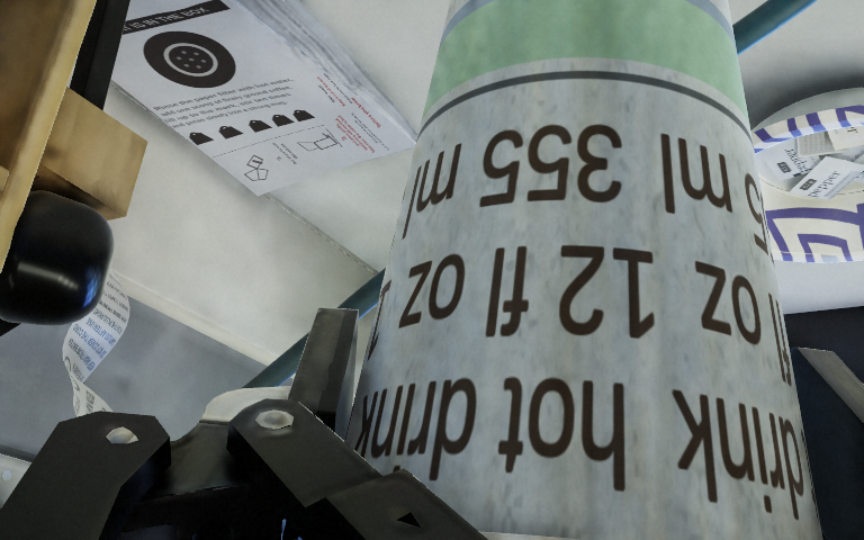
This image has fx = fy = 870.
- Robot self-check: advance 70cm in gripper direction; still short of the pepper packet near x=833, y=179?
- No
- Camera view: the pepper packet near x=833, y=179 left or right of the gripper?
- Right!
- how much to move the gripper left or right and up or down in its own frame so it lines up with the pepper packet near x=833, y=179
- 19.7cm to the right, 4.8cm down
